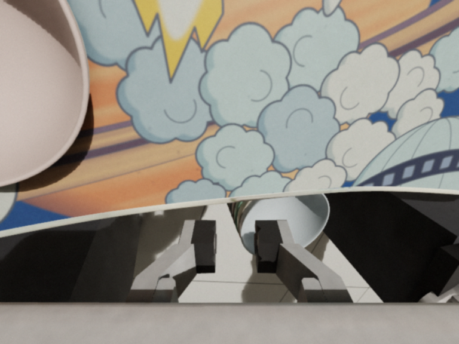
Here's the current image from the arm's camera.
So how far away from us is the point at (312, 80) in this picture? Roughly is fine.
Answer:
~11 centimetres.
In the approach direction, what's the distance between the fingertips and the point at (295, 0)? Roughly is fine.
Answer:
~3 centimetres.
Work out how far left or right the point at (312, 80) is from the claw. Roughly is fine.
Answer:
Right by 4 centimetres.
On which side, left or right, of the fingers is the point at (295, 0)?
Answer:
Right.
